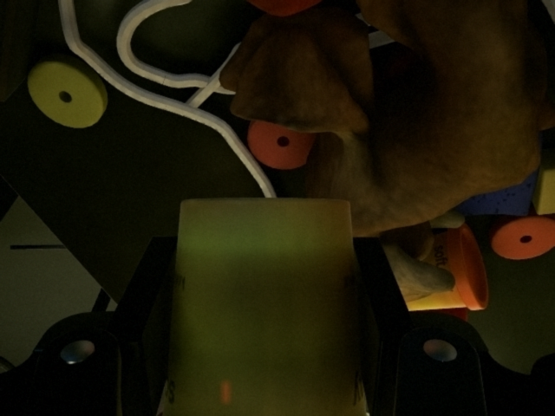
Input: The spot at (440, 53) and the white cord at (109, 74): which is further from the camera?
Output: the white cord at (109, 74)
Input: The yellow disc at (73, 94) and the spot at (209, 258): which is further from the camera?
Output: the yellow disc at (73, 94)
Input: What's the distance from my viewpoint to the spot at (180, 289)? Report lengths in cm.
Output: 9.9 cm
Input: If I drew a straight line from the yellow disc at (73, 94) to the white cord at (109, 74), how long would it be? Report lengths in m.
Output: 0.029 m
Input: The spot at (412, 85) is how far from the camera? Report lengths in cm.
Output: 20.5 cm
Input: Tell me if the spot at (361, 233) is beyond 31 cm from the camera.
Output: nope
